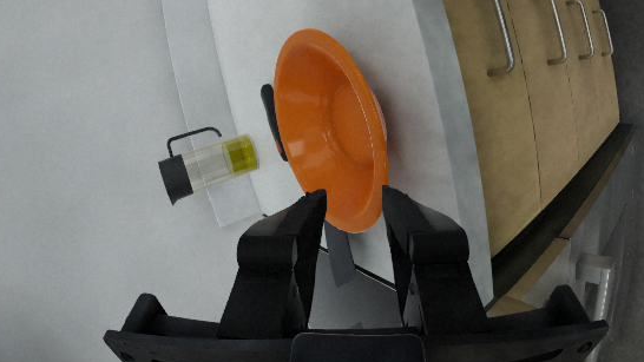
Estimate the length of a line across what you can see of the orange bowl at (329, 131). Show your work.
Actual size: about 16.1 cm
Opposite edges: (299, 29), (366, 229)
Apparent size = sqrt((366 - 299)^2 + (229 - 29)^2) = 211 px
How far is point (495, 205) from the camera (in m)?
0.29
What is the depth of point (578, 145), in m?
0.42
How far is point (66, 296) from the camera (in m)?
0.46
